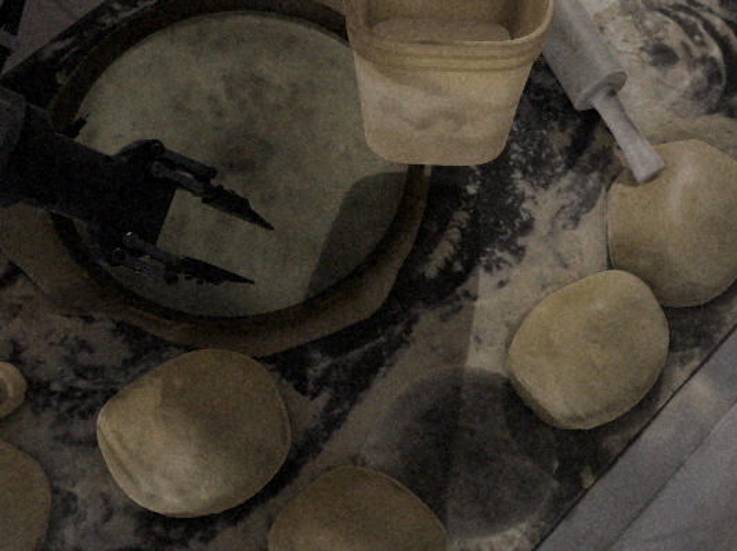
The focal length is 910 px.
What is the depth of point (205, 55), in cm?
104.9
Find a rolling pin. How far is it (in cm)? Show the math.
Pixel: (604, 76)
Edges: (574, 106), (626, 74)
Size in pixels = √((626 − 574)² + (106 − 74)²) = 61 px
True size ≈ 6.7 cm
Depth = focal length × true size ÷ size in pixels = 910 × 6.7 ÷ 61 = 100.0 cm
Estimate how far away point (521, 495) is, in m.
0.903
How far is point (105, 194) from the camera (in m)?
0.599
